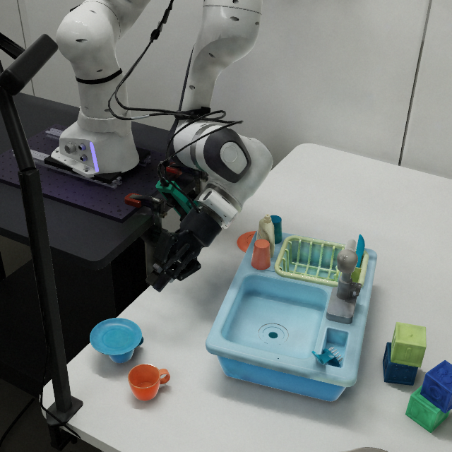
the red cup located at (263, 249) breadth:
37 millimetres.
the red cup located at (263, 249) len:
62 millimetres.
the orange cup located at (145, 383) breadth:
61 millimetres.
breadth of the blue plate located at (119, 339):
98 millimetres.
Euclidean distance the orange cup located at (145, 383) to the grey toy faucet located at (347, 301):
410 millimetres.
